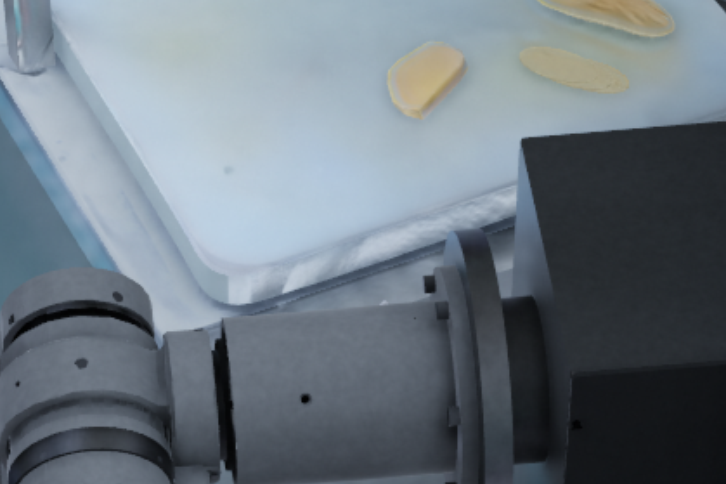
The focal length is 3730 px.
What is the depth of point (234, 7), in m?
2.436
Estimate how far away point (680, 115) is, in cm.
234.6
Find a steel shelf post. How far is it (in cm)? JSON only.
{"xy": [32, 30], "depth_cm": 243.1}
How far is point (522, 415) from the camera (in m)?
1.973
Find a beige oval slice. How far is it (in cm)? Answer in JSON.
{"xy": [565, 61], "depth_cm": 237.9}
